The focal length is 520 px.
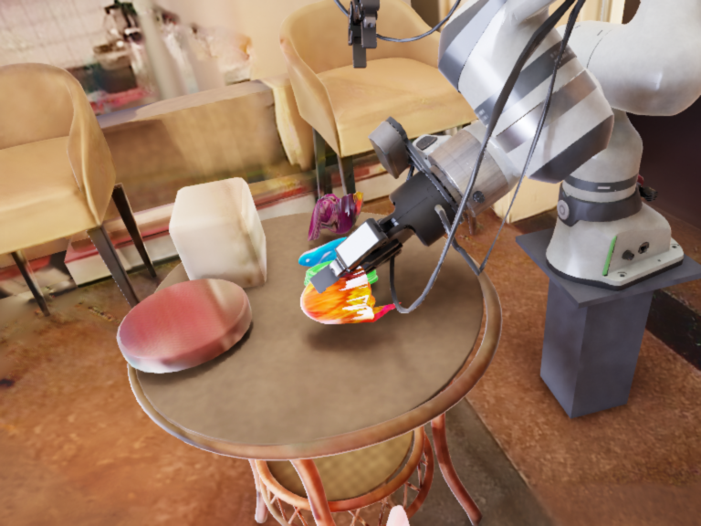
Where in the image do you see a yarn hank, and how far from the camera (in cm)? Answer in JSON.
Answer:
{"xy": [353, 293], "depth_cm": 56.8}

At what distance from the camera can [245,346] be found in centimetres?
62.1

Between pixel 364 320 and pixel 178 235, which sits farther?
pixel 178 235

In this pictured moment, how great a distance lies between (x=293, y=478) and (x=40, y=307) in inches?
50.76

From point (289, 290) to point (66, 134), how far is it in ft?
4.00

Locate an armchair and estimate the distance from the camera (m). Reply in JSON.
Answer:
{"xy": [75, 180], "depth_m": 1.238}

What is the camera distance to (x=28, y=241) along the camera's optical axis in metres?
1.22

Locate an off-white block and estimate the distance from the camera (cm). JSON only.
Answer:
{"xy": [206, 245], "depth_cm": 67.3}

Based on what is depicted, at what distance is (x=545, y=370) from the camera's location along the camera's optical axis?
3.855ft

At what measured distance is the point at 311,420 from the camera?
0.53 metres

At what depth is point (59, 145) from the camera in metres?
1.47

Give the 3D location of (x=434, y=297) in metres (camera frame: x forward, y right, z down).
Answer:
(0.674, 0.109, 0.045)

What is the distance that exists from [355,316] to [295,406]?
0.382ft

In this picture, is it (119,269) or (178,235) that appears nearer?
(178,235)

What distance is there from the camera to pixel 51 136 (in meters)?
1.56

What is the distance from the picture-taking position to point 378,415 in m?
0.53

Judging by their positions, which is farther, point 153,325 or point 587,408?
point 587,408

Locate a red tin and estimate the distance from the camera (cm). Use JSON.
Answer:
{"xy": [214, 321], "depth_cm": 60.8}

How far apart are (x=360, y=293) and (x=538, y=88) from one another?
0.27m

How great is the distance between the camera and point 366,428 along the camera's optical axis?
0.51 metres

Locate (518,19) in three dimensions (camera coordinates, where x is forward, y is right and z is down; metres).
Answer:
(0.421, 0.137, -0.198)
